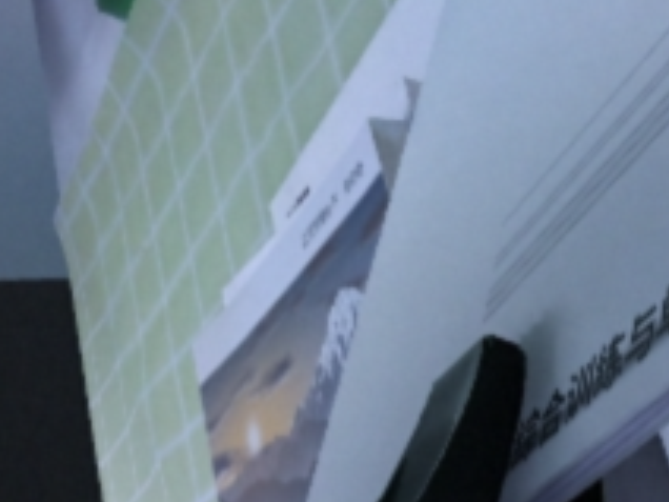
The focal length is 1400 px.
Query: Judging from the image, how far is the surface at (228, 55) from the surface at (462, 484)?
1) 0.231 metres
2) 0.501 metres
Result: 2
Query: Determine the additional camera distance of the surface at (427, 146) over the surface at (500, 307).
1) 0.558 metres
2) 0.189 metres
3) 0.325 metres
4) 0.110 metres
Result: 4
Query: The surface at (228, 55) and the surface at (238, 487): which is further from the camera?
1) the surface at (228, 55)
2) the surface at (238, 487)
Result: 1
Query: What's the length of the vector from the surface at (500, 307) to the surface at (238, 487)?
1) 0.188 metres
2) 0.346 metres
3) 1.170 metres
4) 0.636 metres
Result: 2
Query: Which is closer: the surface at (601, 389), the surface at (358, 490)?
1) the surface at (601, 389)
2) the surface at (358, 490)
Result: 1
